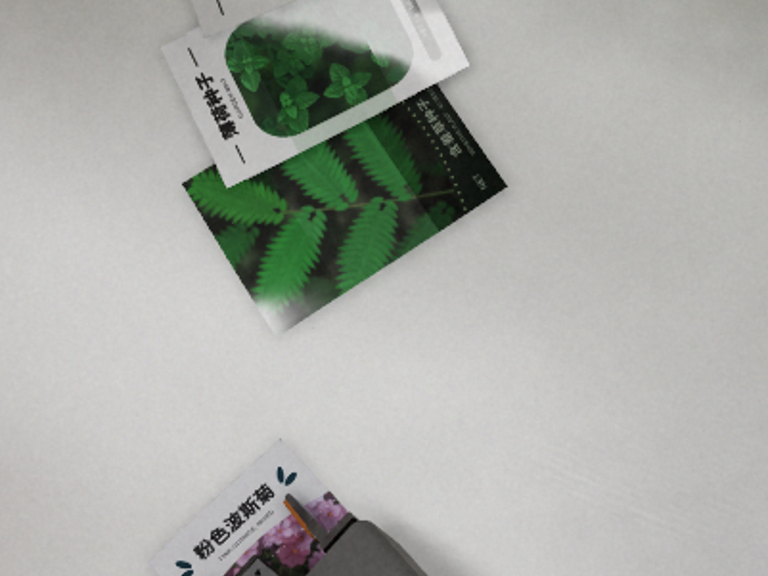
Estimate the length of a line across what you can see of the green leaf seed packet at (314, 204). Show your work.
Physical size ≈ 17.4 cm
Opposite edges: (228, 261), (457, 112)
Size in pixels = √((457 - 228)² + (261 - 112)²) = 273 px
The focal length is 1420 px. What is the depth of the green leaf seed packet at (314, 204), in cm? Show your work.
Distance = focal length · physical size / size in pixels = 1420 · 17.4 / 273 = 90.5 cm
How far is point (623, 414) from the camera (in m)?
0.871
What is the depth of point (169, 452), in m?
0.905
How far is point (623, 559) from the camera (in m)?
0.861
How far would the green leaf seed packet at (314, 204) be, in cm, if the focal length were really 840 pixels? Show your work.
Distance = focal length · physical size / size in pixels = 840 · 17.4 / 273 = 53.5 cm
